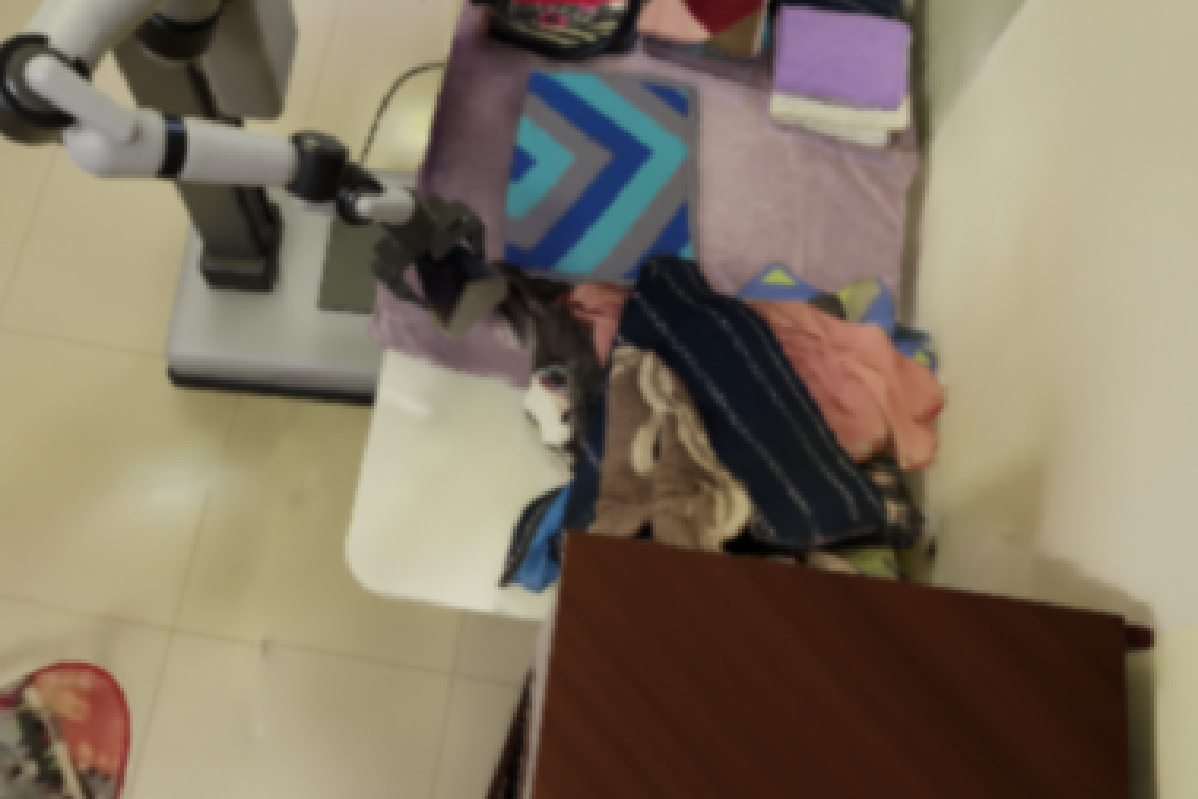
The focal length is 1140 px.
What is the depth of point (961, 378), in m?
1.468
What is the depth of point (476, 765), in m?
2.127
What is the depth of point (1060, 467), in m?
1.150
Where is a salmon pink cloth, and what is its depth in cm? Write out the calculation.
Location: (866, 404)
Edges: (778, 301), (931, 454)
Size in the image = √((931 - 778)² + (454 - 301)²) = 216 px
Actual size ≈ 28.5 cm
Distance = focal length · actual size / size in the image = 1140 · 28.5 / 216 = 150.4 cm
